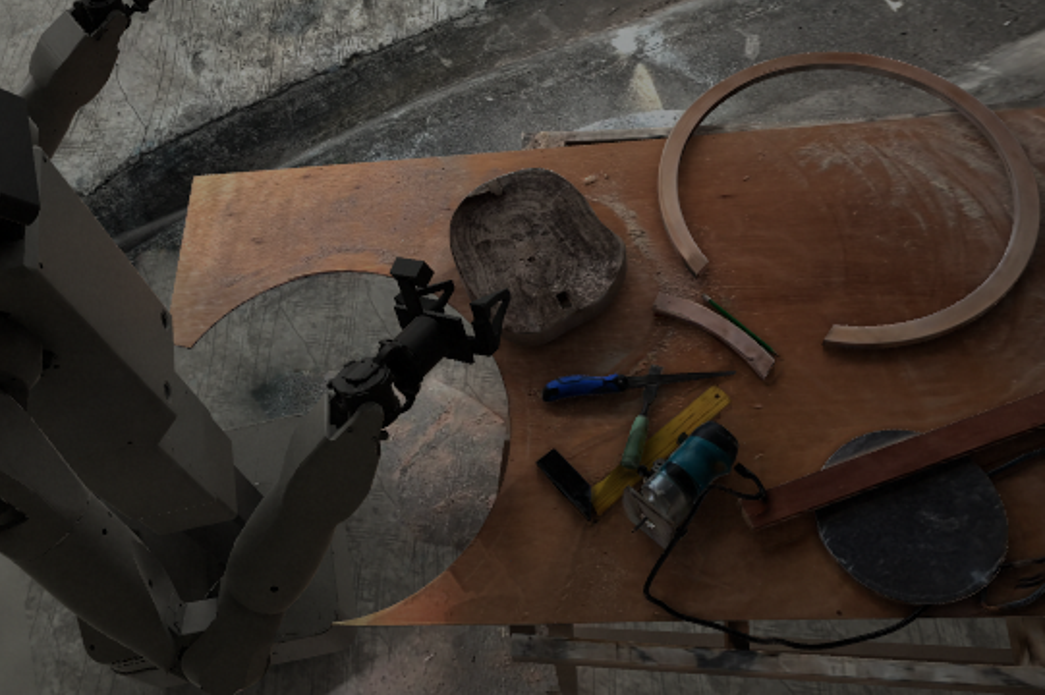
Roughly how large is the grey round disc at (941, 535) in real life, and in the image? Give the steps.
Real size: about 24.7 cm
Endpoints: (842, 571), (1006, 512)
Size in pixels = sqrt((1006 - 842)^2 + (571 - 512)^2) = 174 px
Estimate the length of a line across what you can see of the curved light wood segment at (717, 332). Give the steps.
Real size: about 21.3 cm
Endpoints: (658, 295), (772, 367)
Size in pixels = sqrt((772 - 658)^2 + (367 - 295)^2) = 135 px
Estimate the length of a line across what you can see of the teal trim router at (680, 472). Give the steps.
Real size: about 21.1 cm
Endpoints: (631, 531), (722, 424)
Size in pixels = sqrt((722 - 631)^2 + (531 - 424)^2) = 140 px
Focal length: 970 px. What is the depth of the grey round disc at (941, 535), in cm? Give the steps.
Distance = focal length * real size / size in pixels = 970 * 24.7 / 174 = 137.7 cm
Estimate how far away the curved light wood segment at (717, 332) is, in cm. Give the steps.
Distance = focal length * real size / size in pixels = 970 * 21.3 / 135 = 153.0 cm
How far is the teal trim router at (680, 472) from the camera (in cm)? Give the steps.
Distance = focal length * real size / size in pixels = 970 * 21.1 / 140 = 146.2 cm
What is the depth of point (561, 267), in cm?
162.3
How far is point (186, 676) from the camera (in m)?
1.247
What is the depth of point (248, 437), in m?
2.224
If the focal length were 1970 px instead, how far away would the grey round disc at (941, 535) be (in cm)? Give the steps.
Distance = focal length * real size / size in pixels = 1970 * 24.7 / 174 = 279.6 cm
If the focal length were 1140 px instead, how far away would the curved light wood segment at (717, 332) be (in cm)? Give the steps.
Distance = focal length * real size / size in pixels = 1140 * 21.3 / 135 = 179.9 cm
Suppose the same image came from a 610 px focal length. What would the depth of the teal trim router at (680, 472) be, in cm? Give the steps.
Distance = focal length * real size / size in pixels = 610 * 21.1 / 140 = 91.9 cm
